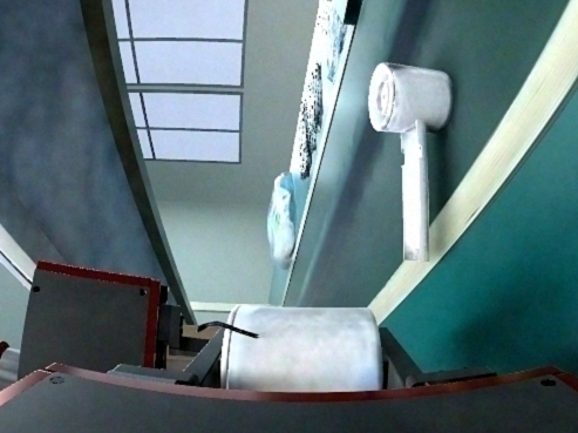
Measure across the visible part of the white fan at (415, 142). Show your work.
Real size ≈ 15.7 cm
Edge pixels: (408, 260), (421, 68)
Apparent size = √((421 - 408)² + (260 - 68)²) = 192 px
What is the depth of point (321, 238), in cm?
81.3
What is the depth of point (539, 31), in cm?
18.2
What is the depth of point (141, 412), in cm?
7.0
